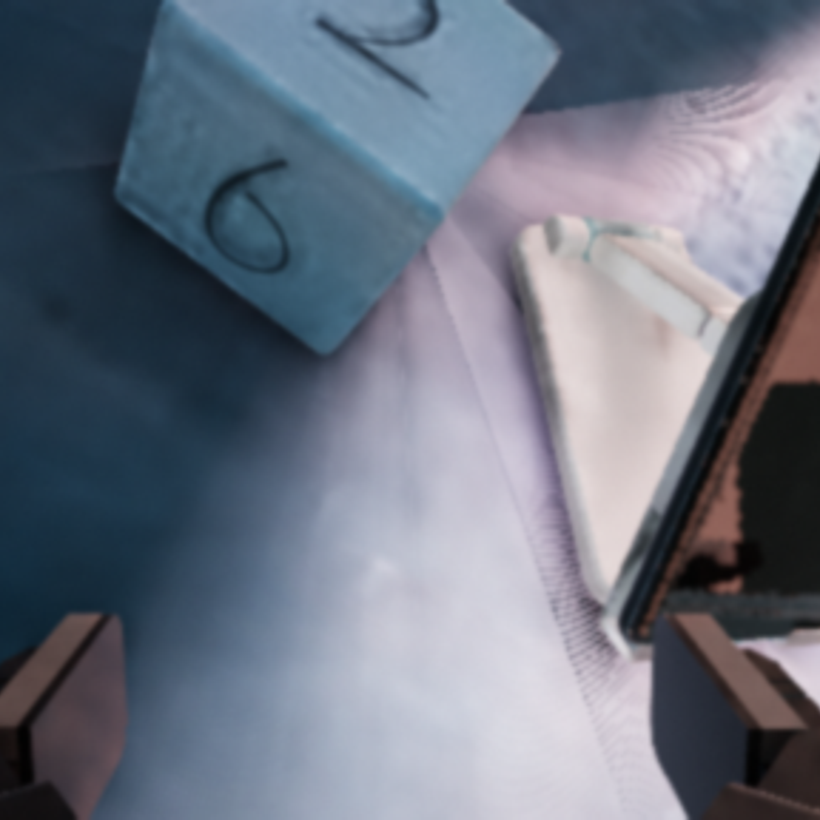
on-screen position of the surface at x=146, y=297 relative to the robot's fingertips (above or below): above
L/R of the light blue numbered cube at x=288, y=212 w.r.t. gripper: left
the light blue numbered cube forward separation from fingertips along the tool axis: 8.6 cm
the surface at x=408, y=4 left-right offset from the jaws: right 0.5 cm
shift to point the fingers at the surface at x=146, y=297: left 6.0 cm, up 4.9 cm
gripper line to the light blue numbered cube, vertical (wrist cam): up 7.0 cm
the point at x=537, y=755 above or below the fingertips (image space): below
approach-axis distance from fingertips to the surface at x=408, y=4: 9.7 cm
